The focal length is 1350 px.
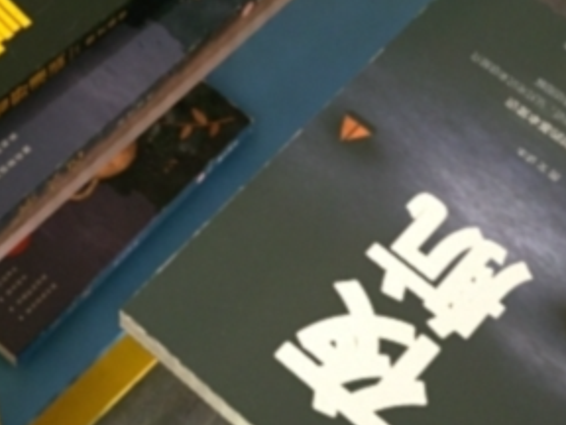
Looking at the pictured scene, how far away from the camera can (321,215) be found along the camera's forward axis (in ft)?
1.605

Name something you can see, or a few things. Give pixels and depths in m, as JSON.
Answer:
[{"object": "black book", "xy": [490, 231], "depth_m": 0.494}]

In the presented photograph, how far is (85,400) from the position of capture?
2.932 ft

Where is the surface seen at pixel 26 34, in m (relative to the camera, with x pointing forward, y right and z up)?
(0.519, -0.100, 0.069)

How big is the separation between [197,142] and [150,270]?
0.084m

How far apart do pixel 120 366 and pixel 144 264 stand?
0.133m

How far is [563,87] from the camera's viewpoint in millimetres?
525

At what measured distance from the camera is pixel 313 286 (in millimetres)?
476

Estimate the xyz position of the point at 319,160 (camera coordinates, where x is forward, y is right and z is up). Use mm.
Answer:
(499, 13, 19)

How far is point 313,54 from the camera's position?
2.862 feet

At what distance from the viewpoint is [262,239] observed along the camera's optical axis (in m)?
0.482

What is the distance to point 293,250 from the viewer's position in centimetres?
48.2

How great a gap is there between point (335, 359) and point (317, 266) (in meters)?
0.034

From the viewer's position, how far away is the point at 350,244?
0.485 metres
